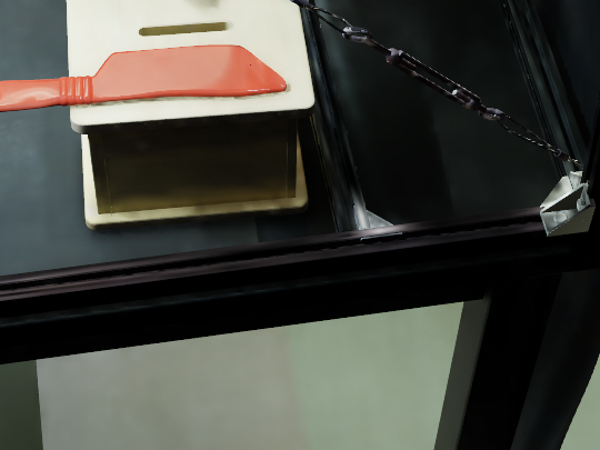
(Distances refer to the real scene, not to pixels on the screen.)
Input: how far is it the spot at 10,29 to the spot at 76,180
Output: 153 millimetres
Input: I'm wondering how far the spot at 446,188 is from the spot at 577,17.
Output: 149 millimetres
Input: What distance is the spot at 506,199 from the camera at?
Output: 998 millimetres
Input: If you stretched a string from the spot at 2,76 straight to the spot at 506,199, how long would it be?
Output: 370 millimetres
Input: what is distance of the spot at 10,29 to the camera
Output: 1081 millimetres
